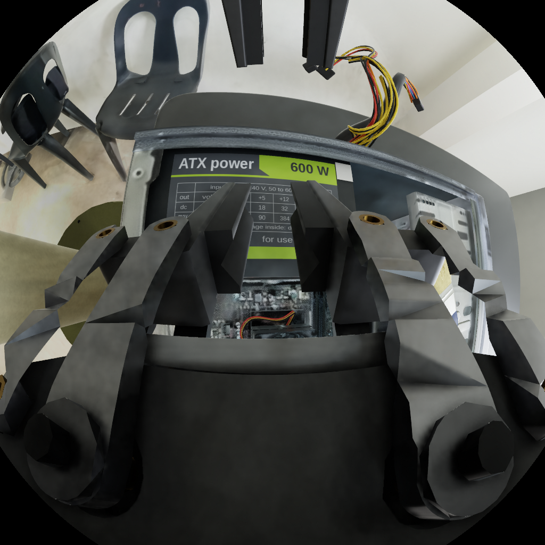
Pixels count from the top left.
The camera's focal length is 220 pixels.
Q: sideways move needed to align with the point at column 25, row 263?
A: Left: 31.5 cm.
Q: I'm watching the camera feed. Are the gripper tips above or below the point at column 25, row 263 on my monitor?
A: Above.
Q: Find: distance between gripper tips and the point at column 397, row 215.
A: 27.2 cm.
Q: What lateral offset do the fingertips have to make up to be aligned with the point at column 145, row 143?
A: Left: 7.9 cm.
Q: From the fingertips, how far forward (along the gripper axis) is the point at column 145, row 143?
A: 3.1 cm.
